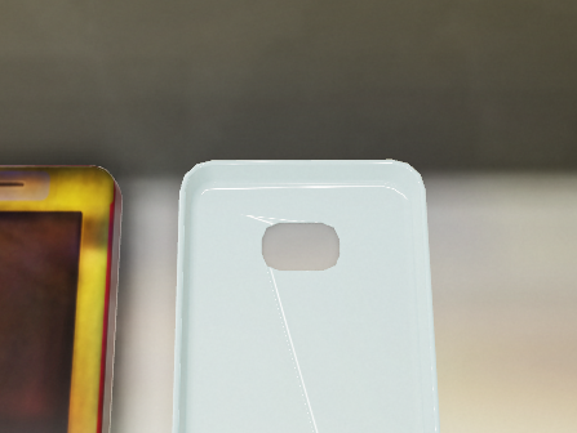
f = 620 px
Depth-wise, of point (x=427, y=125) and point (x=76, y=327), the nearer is point (x=76, y=327).
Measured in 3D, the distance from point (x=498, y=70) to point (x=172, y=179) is 94 millimeters.
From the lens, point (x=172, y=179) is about 163 millimeters away.
